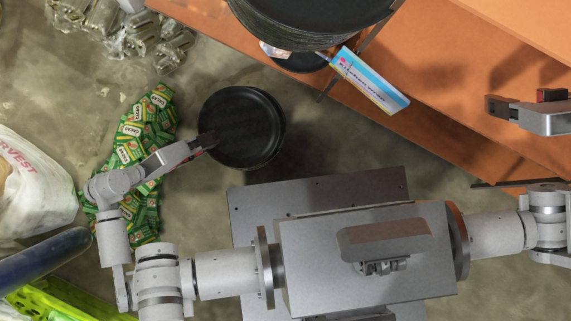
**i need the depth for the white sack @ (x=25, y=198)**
Close to 1.80 meters.

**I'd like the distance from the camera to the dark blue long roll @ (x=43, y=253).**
It's 1.75 meters away.

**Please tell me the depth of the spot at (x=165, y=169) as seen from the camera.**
1.72 meters from the camera.

